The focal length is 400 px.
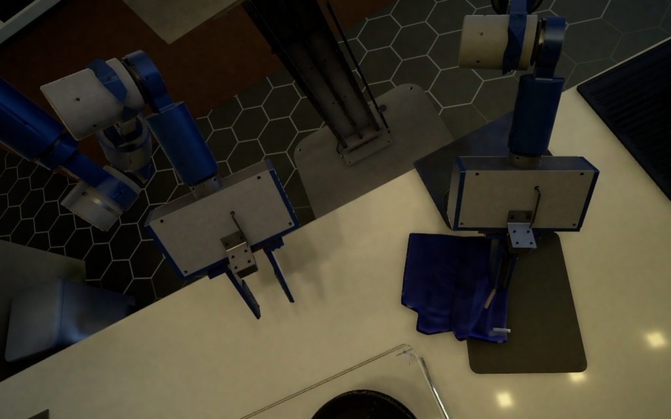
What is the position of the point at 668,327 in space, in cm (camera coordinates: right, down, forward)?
(42.9, 15.2, 52.0)

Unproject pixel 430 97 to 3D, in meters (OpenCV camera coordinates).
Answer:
(0.424, -0.500, 1.794)

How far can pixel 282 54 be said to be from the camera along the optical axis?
3.094ft

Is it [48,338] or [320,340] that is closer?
[320,340]

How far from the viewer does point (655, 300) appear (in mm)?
535

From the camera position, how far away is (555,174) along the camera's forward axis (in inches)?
18.08

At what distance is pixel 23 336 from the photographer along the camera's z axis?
1581 millimetres

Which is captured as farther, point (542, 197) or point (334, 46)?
point (334, 46)

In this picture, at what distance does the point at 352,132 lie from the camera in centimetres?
134.7

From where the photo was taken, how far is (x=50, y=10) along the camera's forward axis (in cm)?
157.5

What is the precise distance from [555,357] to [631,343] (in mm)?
93

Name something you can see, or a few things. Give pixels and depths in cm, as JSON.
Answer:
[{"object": "blue cloth", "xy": [447, 292], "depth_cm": 61.7}]

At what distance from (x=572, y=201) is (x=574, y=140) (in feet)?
0.718

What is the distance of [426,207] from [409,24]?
1.584 metres

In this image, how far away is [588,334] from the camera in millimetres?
548

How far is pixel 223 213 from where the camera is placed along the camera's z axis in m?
0.458

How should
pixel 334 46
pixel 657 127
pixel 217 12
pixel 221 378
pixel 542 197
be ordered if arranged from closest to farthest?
1. pixel 542 197
2. pixel 217 12
3. pixel 657 127
4. pixel 221 378
5. pixel 334 46

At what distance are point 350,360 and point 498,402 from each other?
0.729 feet
